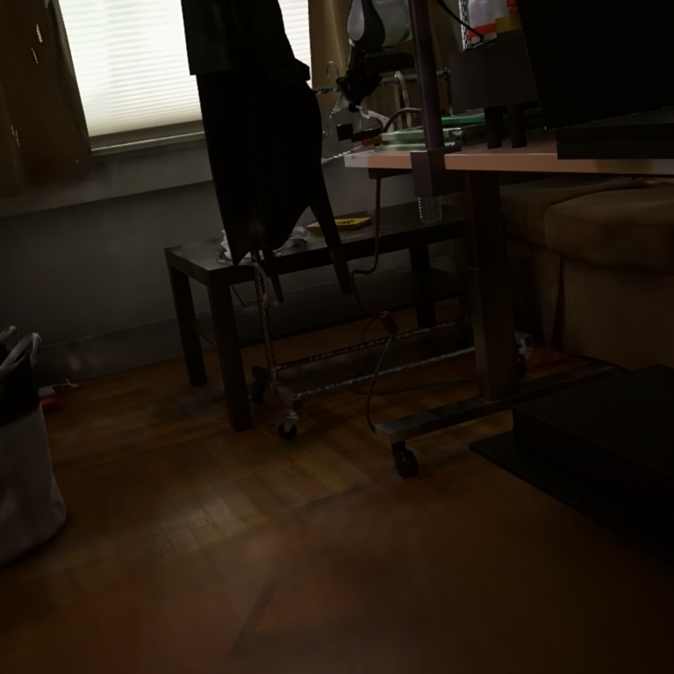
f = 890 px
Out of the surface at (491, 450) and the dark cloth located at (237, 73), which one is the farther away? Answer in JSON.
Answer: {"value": "dark cloth located at (237, 73)"}
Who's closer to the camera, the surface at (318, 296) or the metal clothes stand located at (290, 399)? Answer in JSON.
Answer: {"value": "metal clothes stand located at (290, 399)"}
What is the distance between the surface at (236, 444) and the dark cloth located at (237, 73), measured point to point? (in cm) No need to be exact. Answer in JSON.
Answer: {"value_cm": 94}
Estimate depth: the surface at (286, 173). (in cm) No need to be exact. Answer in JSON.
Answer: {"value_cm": 223}
